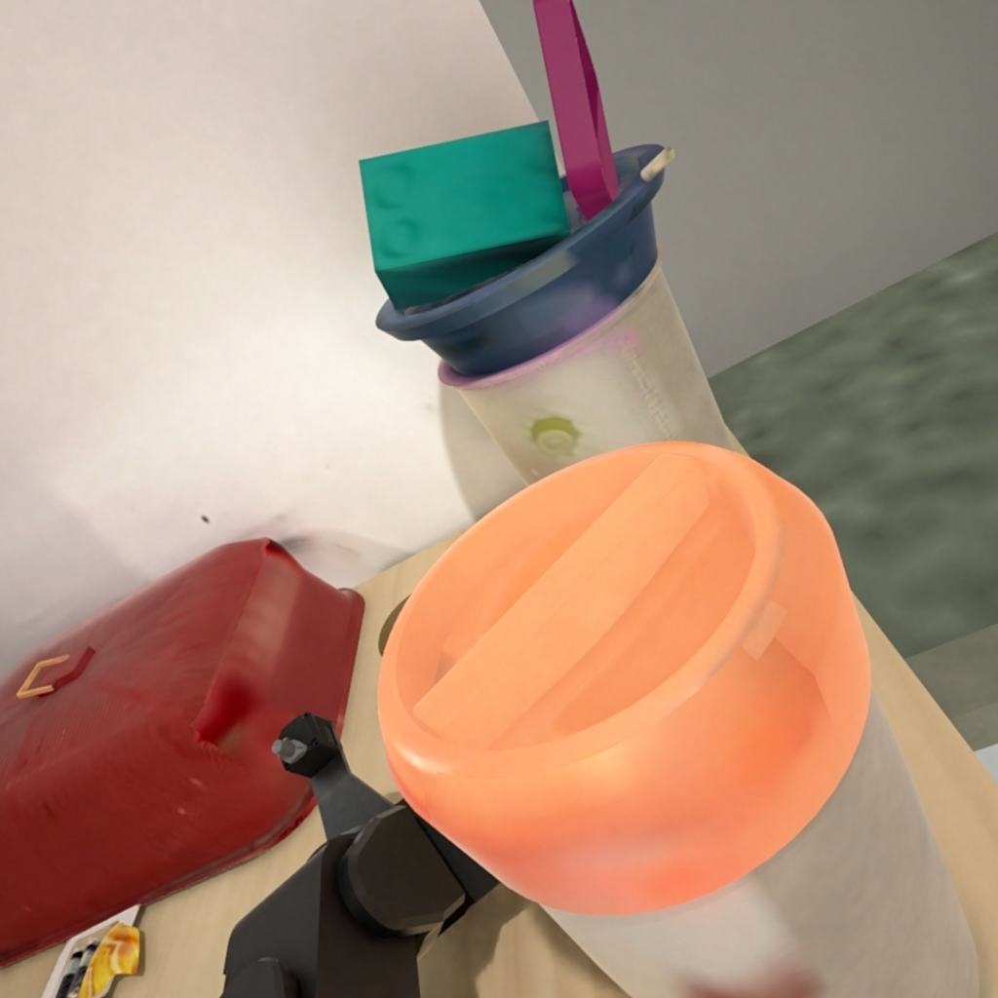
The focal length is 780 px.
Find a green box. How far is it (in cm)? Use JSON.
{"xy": [470, 208], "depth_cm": 51.6}
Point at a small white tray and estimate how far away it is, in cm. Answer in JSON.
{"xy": [104, 961], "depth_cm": 58.9}
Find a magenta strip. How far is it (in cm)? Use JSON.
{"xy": [587, 133], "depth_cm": 46.6}
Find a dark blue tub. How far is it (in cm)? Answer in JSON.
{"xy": [521, 326], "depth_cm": 51.8}
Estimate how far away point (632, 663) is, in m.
0.24
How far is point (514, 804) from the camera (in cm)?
20.1
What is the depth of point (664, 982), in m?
0.25
